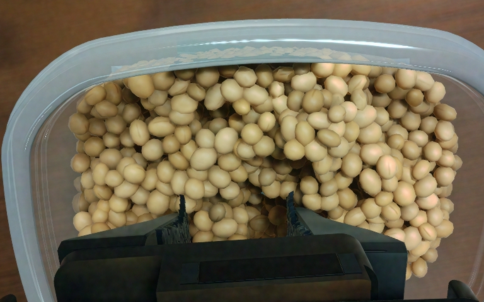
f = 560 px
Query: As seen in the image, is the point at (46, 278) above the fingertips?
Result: No
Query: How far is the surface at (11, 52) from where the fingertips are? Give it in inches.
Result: 4.5 in
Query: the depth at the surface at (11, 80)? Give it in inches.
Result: 9.1 in
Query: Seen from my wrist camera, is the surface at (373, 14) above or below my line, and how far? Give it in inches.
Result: Up by 2.8 in
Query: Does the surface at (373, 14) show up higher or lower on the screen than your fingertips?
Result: Higher
